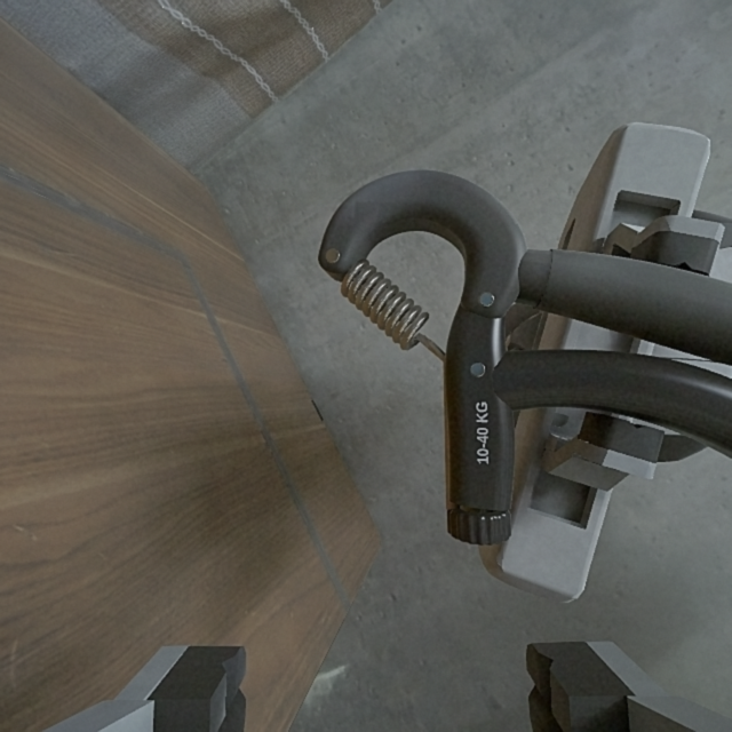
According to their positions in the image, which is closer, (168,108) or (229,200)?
(168,108)

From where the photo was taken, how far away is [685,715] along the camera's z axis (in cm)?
5.5

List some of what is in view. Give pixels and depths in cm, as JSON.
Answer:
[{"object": "hand grip exerciser", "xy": [490, 461], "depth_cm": 12.1}]

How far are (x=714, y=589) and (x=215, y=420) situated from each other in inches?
28.62

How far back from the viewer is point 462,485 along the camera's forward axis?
123 millimetres

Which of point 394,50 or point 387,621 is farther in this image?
point 394,50

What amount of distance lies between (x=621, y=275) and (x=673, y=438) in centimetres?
21.6

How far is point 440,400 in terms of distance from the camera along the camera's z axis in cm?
69.3

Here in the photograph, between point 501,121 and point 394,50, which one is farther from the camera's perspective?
point 394,50

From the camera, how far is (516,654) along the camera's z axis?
0.639 meters

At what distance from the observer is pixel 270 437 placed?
0.514 meters

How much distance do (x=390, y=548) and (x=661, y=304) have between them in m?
0.661

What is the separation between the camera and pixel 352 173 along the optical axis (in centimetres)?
75.8

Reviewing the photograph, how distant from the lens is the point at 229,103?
702mm

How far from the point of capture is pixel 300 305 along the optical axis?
2.486 feet

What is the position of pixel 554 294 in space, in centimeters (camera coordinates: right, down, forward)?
(5.5, -2.1, 12.1)

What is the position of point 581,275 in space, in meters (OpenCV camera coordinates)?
(0.062, -0.026, 0.118)

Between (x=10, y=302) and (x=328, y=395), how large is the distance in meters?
0.498
